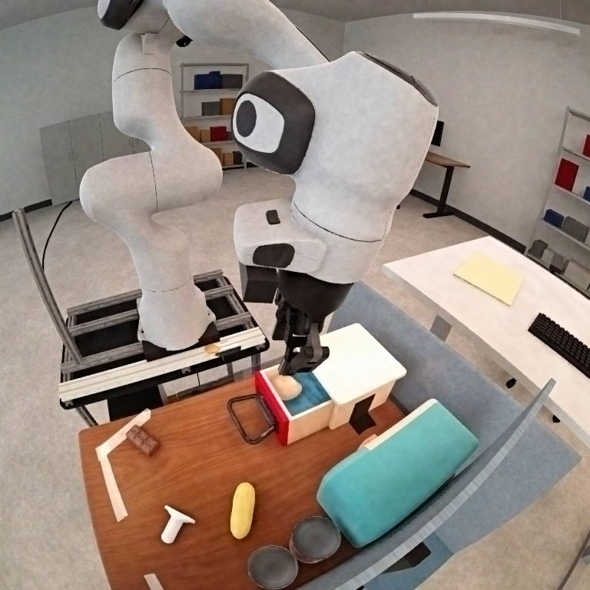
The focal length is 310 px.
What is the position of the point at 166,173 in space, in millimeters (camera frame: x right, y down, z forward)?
(-202, -191, 427)

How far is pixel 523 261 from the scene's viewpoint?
1.038 metres

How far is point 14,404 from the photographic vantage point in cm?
104.1

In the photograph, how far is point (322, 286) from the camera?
0.875 ft

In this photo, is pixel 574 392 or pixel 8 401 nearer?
pixel 574 392

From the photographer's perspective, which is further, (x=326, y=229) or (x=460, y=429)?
(x=460, y=429)

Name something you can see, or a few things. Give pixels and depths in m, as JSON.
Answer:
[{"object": "white drawer cabinet", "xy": [356, 379], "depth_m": 0.489}, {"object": "black keyboard", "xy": [543, 328], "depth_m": 0.653}, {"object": "teal toy microwave", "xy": [366, 514], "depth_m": 0.277}, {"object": "red fronted drawer", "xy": [297, 430], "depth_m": 0.471}, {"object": "yellow corn", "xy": [243, 490], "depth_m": 0.385}]

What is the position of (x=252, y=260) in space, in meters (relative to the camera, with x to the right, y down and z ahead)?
(-0.033, -0.027, 0.236)

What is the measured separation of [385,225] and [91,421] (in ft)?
2.525

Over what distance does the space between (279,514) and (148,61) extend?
747 millimetres

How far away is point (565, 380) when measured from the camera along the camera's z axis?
0.522 m

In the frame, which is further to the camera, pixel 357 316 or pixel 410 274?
pixel 410 274

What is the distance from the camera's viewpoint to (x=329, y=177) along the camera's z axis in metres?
0.203

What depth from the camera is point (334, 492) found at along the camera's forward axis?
31.2 cm

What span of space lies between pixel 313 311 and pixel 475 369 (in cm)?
36.3

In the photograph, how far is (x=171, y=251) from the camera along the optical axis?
1.648 ft

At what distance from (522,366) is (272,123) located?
72.4cm

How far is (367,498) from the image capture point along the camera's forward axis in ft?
0.944
